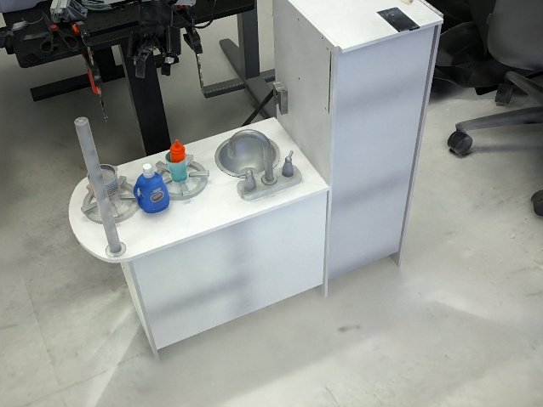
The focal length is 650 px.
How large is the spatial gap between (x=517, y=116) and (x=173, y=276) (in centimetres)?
132.5

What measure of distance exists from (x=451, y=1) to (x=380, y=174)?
135.3cm

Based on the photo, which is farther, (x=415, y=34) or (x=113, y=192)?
(x=113, y=192)

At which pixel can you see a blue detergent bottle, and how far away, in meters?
(157, 192), 1.458 meters

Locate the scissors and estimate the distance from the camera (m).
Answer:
[50,27], 1.583 m

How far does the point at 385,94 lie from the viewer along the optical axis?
4.738 ft

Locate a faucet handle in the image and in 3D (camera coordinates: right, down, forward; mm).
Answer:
(248, 185), at (-52, -41, 1513)

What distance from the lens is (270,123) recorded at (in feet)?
5.649

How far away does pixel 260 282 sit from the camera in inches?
66.69

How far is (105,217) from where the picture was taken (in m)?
1.335

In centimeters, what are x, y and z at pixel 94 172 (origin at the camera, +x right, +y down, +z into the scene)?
(-34.0, -5.9, 124.9)

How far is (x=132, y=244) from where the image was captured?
143.7 cm

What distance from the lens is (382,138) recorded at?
1537 mm

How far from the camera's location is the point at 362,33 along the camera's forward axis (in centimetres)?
131.0

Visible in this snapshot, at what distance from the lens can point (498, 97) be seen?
96.53 inches

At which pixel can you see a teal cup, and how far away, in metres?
[176,174], 1.532 metres

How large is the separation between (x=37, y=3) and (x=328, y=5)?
31.42 inches

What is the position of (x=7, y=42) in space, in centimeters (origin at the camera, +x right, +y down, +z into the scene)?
(-65.2, -39.7, 160.9)

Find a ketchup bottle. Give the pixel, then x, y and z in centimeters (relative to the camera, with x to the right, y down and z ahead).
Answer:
(175,150), at (-21.9, -12.0, 148.9)

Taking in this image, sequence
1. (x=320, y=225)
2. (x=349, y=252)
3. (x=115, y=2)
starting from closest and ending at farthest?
(x=115, y=2) < (x=320, y=225) < (x=349, y=252)

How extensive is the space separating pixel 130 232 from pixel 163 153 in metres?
0.271

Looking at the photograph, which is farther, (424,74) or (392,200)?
(392,200)
